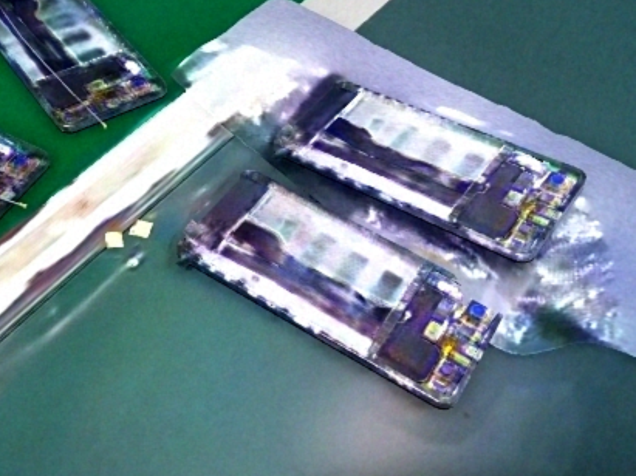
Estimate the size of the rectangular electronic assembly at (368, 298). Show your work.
Physical size ≈ 16.3 cm
Edge pixels: (209, 210), (479, 360)
Apparent size = sqrt((479 - 209)^2 + (360 - 210)^2) = 309 px
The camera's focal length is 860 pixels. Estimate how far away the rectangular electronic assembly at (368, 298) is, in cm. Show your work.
Distance = focal length * physical size / apparent size = 860 * 16.3 / 309 = 45.4 cm
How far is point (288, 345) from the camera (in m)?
0.434
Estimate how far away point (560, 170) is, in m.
0.477
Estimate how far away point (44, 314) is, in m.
0.436
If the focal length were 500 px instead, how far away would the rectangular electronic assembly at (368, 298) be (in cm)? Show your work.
Distance = focal length * physical size / apparent size = 500 * 16.3 / 309 = 26.4 cm
